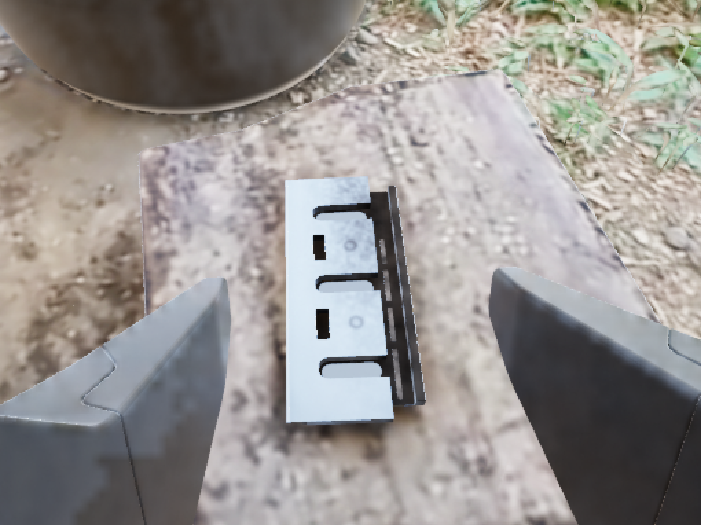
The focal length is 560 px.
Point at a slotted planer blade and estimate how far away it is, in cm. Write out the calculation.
Location: (336, 239)
Edge pixels: (286, 300), (412, 300)
Span in the image = 412 - 286 = 126 px
Actual span ≈ 3.6 cm
Distance from the camera = focal length * actual span / span in the image = 560 * 3.6 / 126 = 16.0 cm
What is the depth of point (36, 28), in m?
0.253
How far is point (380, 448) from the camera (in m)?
0.148
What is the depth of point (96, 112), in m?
0.303
